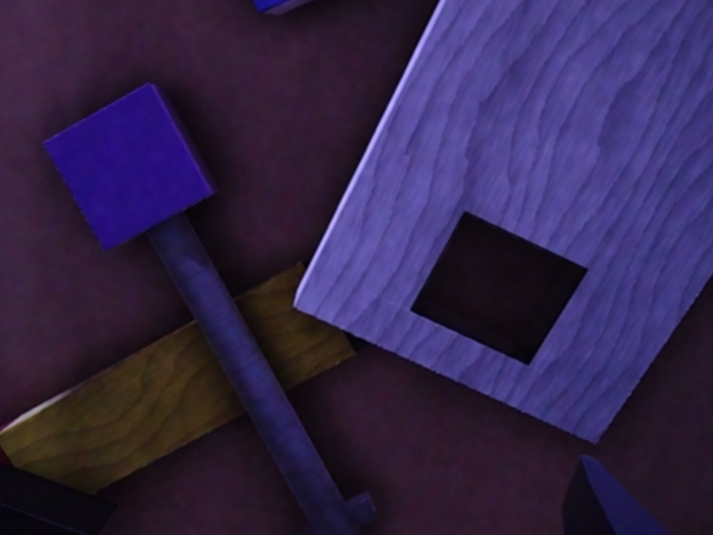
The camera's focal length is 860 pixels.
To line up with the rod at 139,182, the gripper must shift left.
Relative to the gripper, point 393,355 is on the right.
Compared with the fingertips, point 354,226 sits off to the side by 1.8cm to the right.
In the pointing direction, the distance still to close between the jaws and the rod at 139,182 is 9.6cm.
